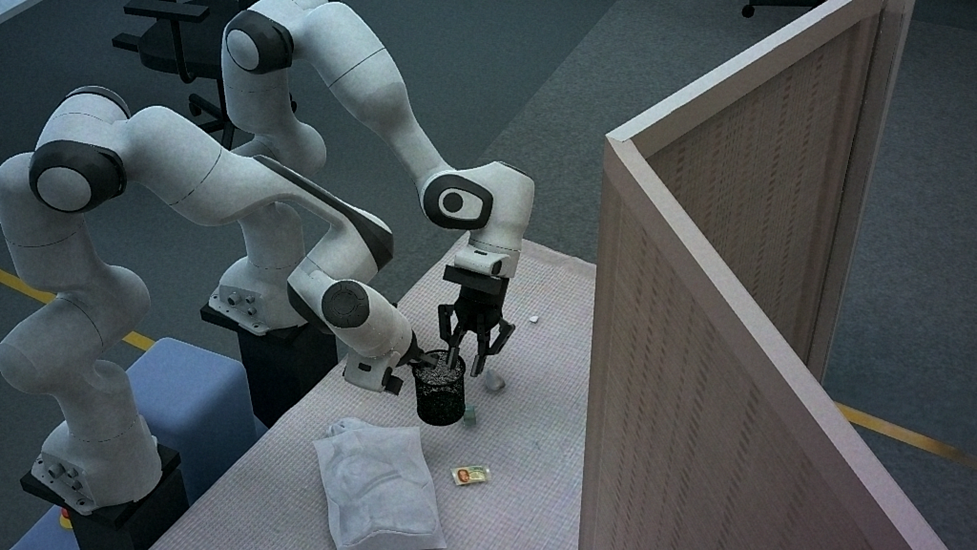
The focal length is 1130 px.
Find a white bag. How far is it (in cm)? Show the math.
Pixel: (393, 489)
Edge pixels: (327, 503), (433, 482)
Apparent size = √((433 − 327)² + (503 − 482)²) = 108 px
Real size ≈ 18.0 cm
Depth = focal length × real size / apparent size = 1130 × 18.0 / 108 = 188.3 cm
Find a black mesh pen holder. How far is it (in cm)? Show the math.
Pixel: (443, 409)
Edge pixels: (438, 349), (438, 426)
Apparent size = 426 − 349 = 77 px
Real size ≈ 13.1 cm
Depth = focal length × real size / apparent size = 1130 × 13.1 / 77 = 192.2 cm
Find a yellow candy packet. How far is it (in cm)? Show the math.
Pixel: (464, 475)
Edge pixels: (453, 477), (490, 472)
Apparent size = √((490 − 453)² + (477 − 472)²) = 37 px
Real size ≈ 6.5 cm
Depth = focal length × real size / apparent size = 1130 × 6.5 / 37 = 198.5 cm
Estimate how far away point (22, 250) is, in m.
1.581
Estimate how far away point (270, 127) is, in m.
1.979
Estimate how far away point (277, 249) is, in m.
2.141
